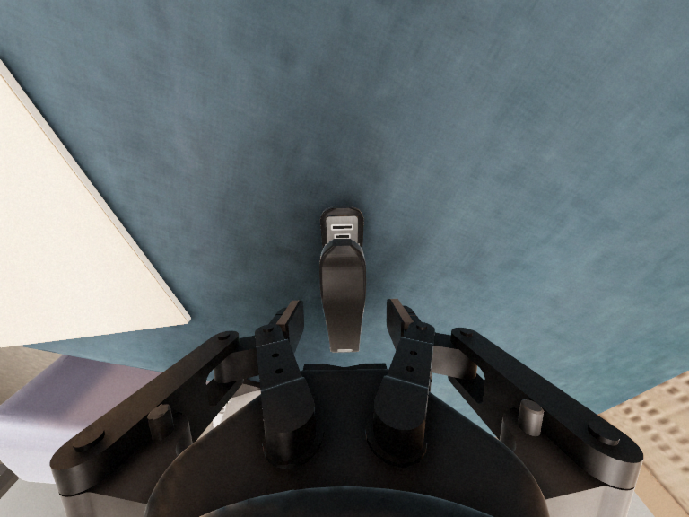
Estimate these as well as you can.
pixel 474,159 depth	5.7 in
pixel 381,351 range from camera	9.7 in
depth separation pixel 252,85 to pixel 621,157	0.8 in
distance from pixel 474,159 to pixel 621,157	3.9 in
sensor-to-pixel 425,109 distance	5.1 in
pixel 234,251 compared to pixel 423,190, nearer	pixel 423,190
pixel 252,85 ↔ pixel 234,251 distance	4.5 in
